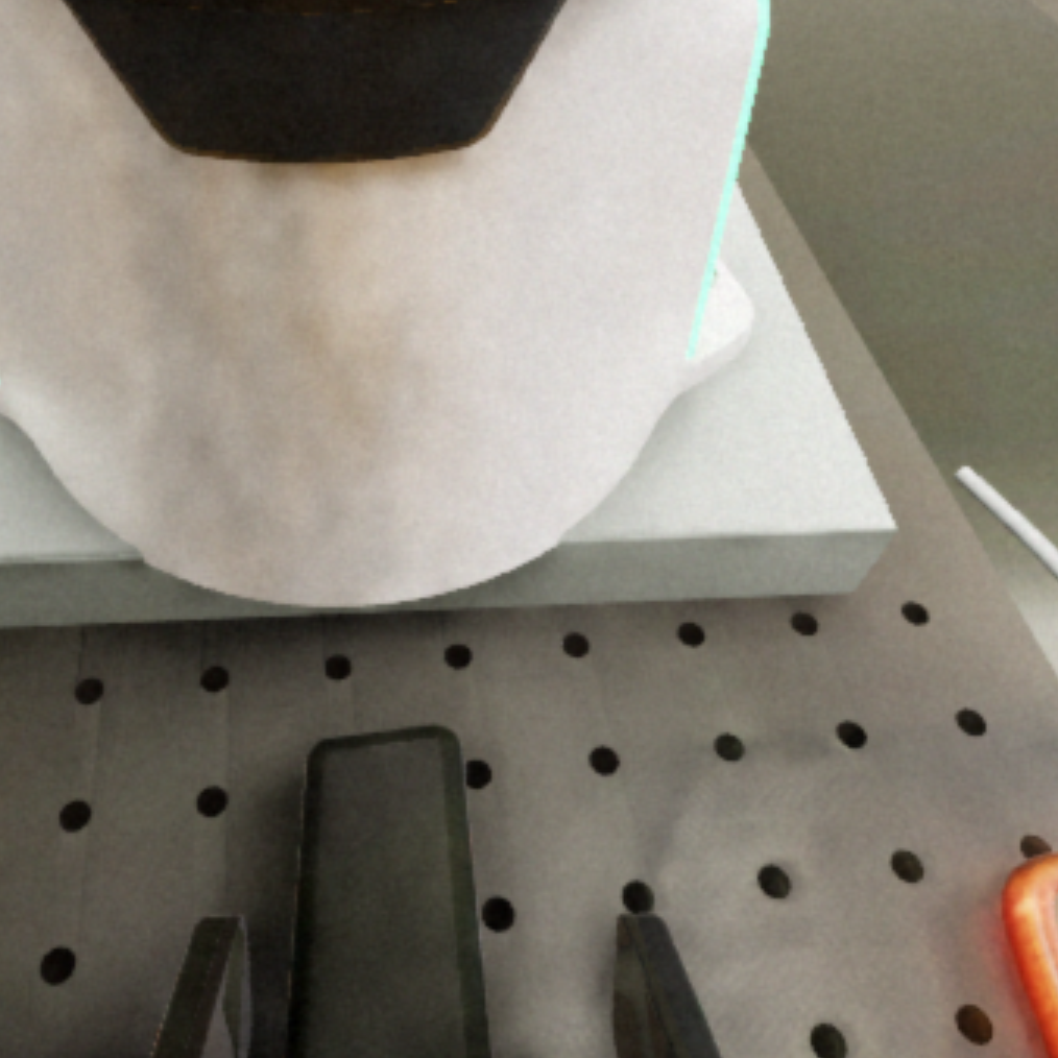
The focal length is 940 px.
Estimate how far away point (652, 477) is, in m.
0.19
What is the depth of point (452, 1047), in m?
0.14
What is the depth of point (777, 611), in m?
0.20
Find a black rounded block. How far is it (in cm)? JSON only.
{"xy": [386, 890], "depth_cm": 15.1}
